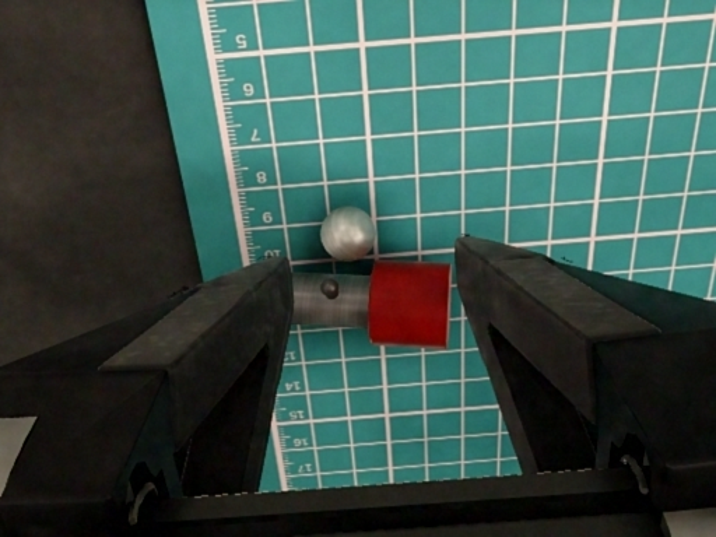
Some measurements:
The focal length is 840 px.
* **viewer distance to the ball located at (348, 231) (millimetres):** 177
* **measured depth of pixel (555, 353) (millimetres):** 109
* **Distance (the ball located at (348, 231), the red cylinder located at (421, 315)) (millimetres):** 24
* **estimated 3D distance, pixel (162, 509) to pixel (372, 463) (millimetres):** 146
